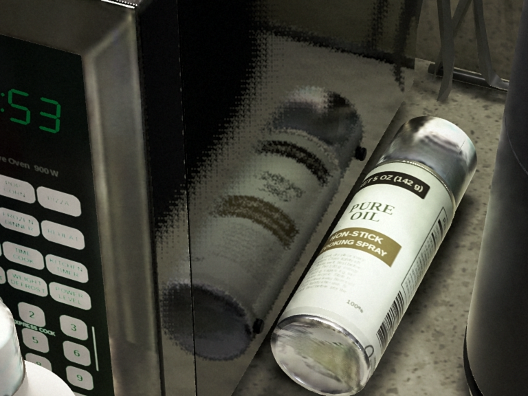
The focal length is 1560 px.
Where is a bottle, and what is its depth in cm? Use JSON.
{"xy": [385, 233], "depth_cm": 77.5}
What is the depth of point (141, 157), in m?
0.56
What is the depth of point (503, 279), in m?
0.69
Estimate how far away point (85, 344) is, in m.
0.63
